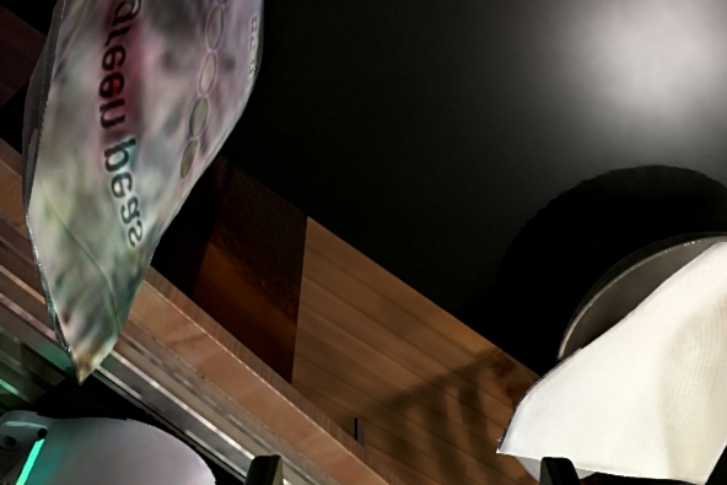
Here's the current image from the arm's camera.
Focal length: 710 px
With respect to the gripper tips, the lateral displacement of the white napkin near (623, 411) is 145 millimetres right.
The fingertips would come level with the white napkin near (623, 411) after a forward move of 265 millimetres.
In the photo, the surface at (707, 381) is found to the right of the gripper.
The lateral offset of the surface at (512, 147) from the gripper fingertips is 66 millimetres right.
The left-right offset of the surface at (292, 102) with respect to the end effector is 59 millimetres left.
The gripper's remaining advance to be level with the surface at (707, 381) is 273 millimetres.
The image puts the surface at (512, 147) at a depth of 411 millimetres.
